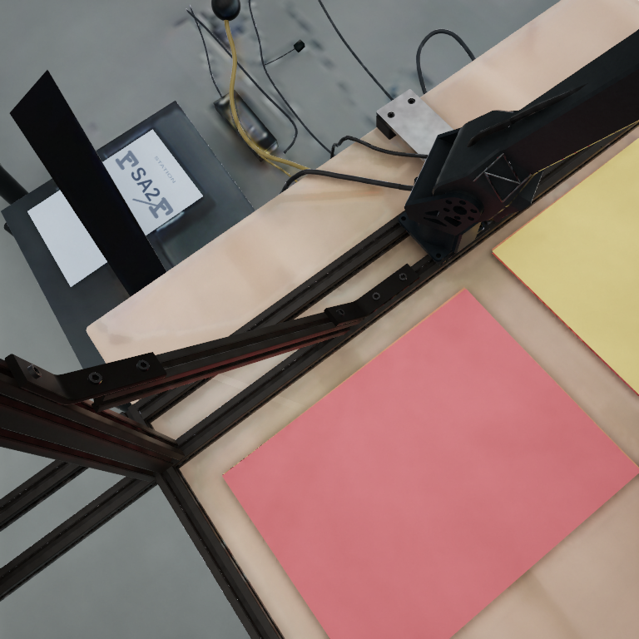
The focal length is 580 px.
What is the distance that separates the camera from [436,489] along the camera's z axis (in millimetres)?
524

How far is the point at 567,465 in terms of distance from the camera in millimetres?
521

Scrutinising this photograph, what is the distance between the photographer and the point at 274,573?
0.517m

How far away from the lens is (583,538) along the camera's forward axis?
0.504 meters

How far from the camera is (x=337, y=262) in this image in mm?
597

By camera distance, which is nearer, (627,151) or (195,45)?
(627,151)

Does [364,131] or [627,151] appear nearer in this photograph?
[627,151]

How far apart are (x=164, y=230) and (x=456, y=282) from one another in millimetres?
925

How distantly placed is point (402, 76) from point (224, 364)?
4.926 ft

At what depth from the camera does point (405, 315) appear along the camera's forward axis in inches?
23.26

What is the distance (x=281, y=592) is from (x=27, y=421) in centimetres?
29.4

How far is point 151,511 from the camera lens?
4.366 feet

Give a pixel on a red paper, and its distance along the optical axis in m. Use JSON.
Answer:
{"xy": [440, 443], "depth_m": 0.538}

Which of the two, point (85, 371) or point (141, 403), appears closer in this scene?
point (85, 371)

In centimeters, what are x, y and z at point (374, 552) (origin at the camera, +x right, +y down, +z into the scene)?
(4.9, 20.7, 51.1)

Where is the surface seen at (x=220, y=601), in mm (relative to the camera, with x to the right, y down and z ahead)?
(-214, 612, 1248)

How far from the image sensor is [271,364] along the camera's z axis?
0.585m

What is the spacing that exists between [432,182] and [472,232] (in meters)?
0.070
